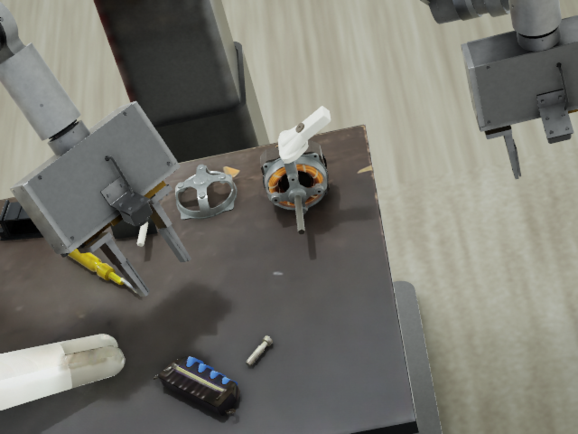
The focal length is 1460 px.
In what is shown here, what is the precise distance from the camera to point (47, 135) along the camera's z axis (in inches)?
57.52

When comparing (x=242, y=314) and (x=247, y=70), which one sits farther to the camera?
(x=247, y=70)

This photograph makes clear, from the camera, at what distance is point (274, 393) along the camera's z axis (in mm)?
1491

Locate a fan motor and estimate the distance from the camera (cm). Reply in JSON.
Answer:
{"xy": [286, 180], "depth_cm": 166.1}

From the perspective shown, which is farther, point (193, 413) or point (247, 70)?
point (247, 70)

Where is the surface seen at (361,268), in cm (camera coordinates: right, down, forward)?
(7.9, 5.6, 159.6)

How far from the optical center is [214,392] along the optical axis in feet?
4.872

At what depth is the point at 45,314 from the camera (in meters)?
1.647

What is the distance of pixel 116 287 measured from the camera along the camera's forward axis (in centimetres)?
165.4

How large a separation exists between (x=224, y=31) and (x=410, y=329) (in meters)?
0.804

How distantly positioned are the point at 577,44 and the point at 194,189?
52.6 centimetres

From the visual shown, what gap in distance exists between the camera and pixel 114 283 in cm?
166.0

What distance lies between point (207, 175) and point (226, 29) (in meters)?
0.334

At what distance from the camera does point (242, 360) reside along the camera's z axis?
153.4 cm

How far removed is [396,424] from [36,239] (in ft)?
1.780

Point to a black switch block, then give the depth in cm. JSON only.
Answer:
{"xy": [187, 382], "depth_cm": 150.3}

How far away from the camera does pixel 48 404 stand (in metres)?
1.545

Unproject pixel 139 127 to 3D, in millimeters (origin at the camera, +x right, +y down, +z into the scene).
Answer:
(-153, -91, 1498)

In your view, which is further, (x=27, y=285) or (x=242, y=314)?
(x=27, y=285)

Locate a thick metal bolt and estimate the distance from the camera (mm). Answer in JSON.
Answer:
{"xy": [260, 349], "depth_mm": 1529}
